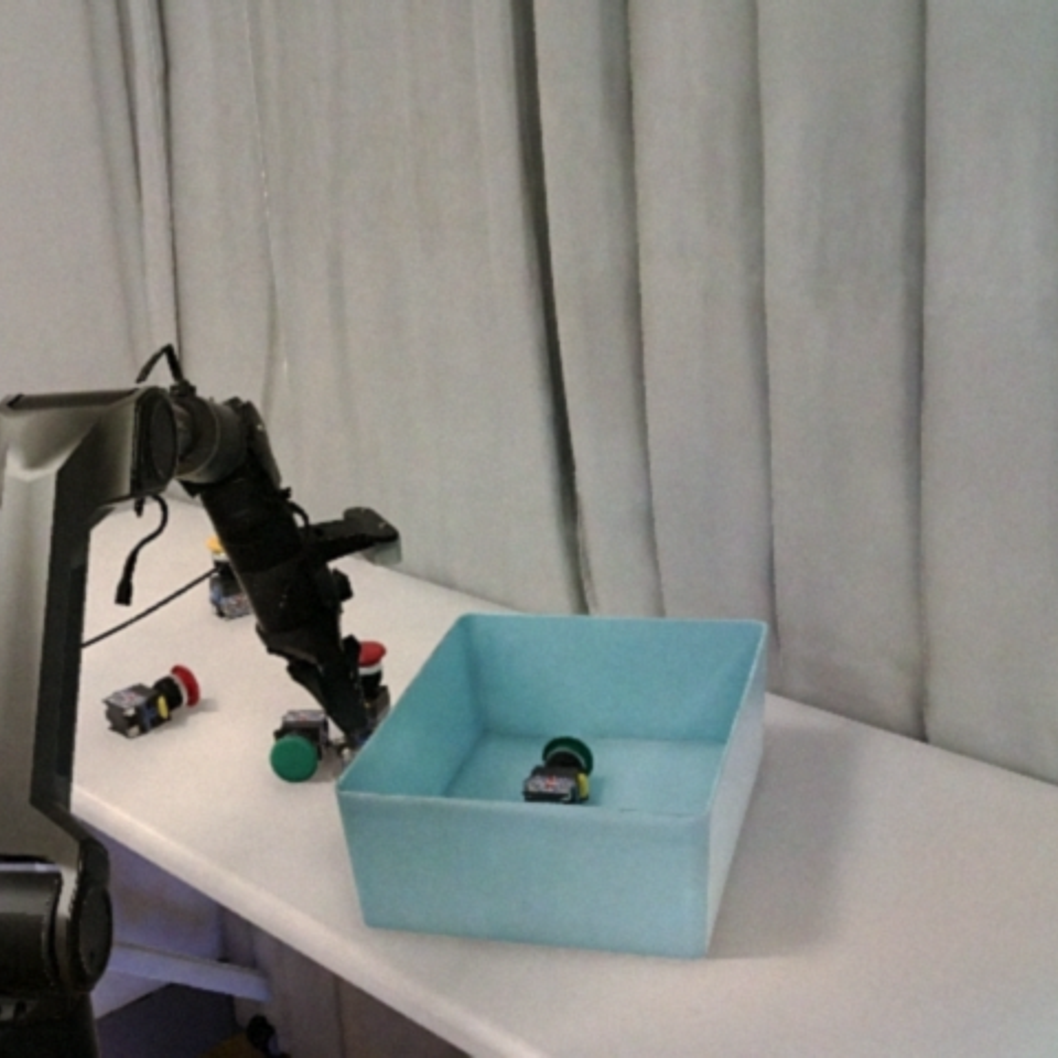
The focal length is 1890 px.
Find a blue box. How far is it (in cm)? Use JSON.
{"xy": [499, 706], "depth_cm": 148.9}
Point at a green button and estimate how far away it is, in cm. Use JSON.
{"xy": [300, 763], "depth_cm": 144.1}
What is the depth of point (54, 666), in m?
0.98
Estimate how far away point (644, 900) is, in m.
1.15
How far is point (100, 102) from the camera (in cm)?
205.1
